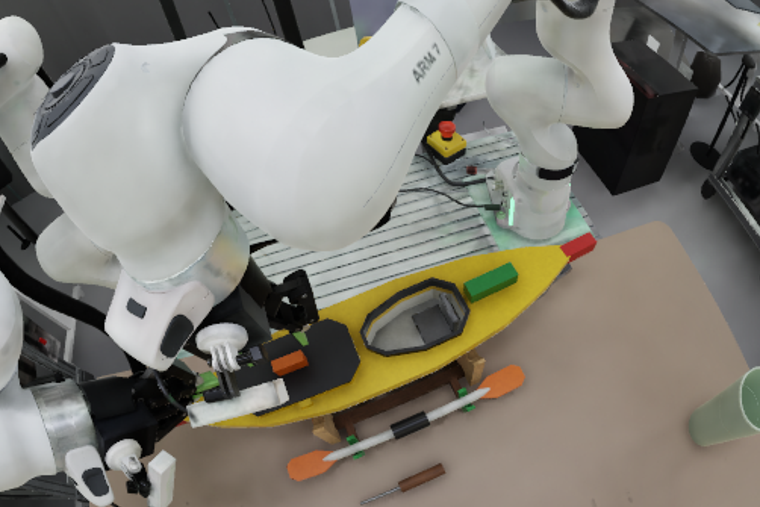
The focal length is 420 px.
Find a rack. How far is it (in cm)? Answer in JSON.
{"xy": [467, 365], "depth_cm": 55.9}
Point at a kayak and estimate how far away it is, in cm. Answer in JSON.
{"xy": [398, 341], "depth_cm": 56.0}
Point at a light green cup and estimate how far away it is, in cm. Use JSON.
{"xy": [736, 403], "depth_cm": 35.3}
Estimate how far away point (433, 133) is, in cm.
103.6
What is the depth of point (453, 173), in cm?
102.2
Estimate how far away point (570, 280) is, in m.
0.655
